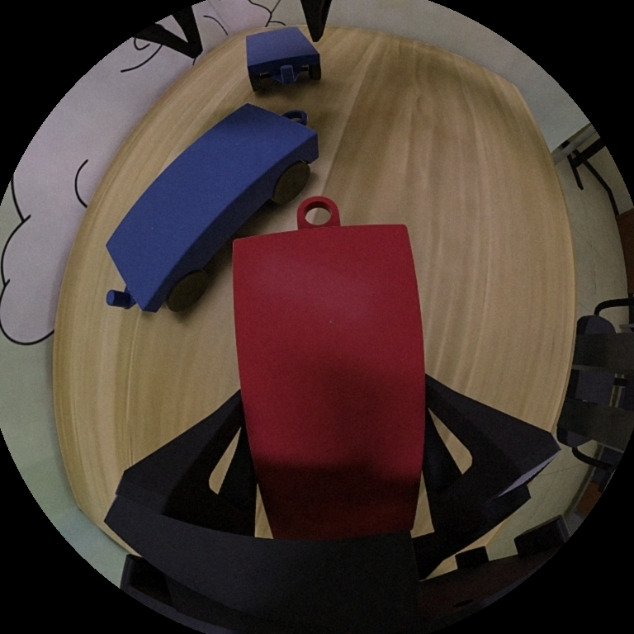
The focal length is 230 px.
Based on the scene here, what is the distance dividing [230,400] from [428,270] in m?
0.144

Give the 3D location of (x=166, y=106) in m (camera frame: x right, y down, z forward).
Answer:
(-0.208, -0.291, 0.175)

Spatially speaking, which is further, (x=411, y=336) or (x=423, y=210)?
(x=423, y=210)

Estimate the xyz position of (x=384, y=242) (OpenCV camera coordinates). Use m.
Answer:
(0.026, -0.029, 0.084)

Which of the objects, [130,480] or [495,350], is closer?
[130,480]

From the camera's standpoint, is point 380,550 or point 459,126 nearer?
point 380,550

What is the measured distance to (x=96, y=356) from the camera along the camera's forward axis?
5.99 inches

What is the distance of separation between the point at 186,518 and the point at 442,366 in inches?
6.28

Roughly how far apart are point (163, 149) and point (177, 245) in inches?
7.07

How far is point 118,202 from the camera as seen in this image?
0.163m

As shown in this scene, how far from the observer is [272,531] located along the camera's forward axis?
78 millimetres

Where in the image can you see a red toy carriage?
(342, 378)

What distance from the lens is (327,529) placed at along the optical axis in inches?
3.04

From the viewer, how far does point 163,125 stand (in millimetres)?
170

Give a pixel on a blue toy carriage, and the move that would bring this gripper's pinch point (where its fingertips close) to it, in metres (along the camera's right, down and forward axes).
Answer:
(220,176), offset (-0.063, -0.114, 0.000)

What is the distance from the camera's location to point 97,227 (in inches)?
6.42

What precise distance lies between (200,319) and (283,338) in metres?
0.096

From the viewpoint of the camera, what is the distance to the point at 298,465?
8.0 centimetres

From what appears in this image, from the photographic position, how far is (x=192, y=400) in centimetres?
14.6
